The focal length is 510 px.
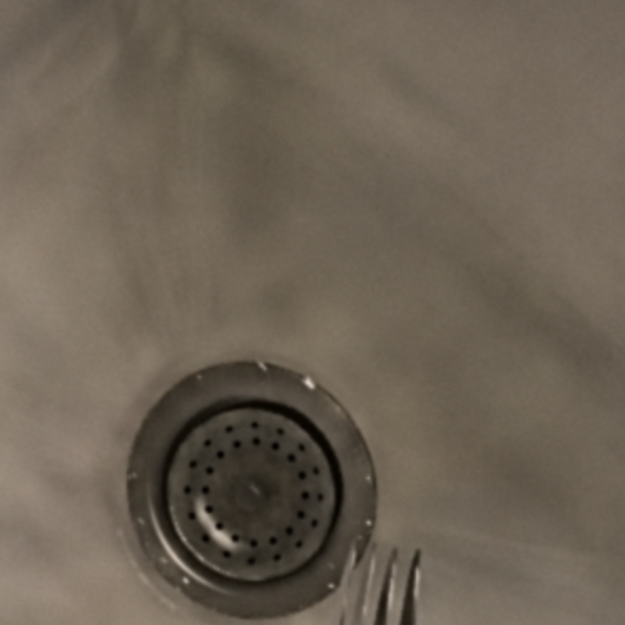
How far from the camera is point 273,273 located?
0.712 feet

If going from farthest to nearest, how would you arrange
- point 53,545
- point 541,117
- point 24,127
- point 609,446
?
1. point 24,127
2. point 53,545
3. point 609,446
4. point 541,117

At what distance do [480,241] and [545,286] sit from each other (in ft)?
0.102

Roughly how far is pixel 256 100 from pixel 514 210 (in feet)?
0.415

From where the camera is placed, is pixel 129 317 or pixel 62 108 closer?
pixel 129 317

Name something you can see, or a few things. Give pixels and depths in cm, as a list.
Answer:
- sink drain strainer (277, 495): 23.6 cm

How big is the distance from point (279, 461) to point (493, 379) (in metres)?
0.109

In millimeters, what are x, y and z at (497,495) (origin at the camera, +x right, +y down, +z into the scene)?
(74, 73, 188)

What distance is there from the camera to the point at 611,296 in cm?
16.8

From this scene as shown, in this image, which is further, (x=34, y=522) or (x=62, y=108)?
(x=62, y=108)

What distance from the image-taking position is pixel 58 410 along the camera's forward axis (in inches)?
8.67

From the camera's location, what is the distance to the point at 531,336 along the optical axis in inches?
7.55

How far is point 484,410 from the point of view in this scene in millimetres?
193

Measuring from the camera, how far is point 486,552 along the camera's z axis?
18.5 centimetres

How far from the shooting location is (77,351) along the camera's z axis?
0.224 metres

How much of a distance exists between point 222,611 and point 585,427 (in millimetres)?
181

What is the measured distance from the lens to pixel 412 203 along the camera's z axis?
206mm

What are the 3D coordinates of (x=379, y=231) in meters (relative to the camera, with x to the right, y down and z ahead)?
(0.026, -0.034, 0.210)
